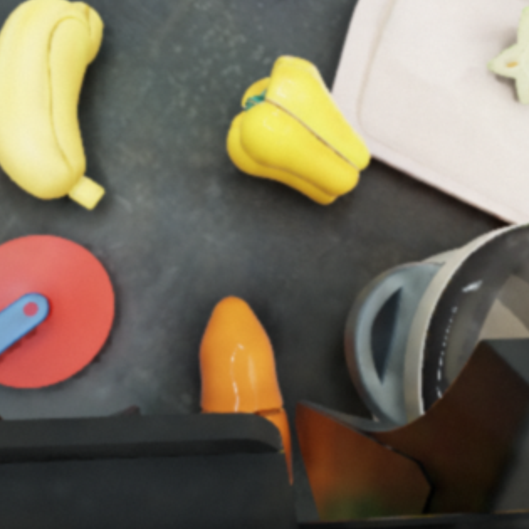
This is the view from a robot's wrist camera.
The estimated length of the toy bell pepper seen at (269, 150) is six centimetres.
The estimated distance from the toy pizza cutter seen at (46, 336) to the toy bell pepper seen at (269, 150) is eleven centimetres.
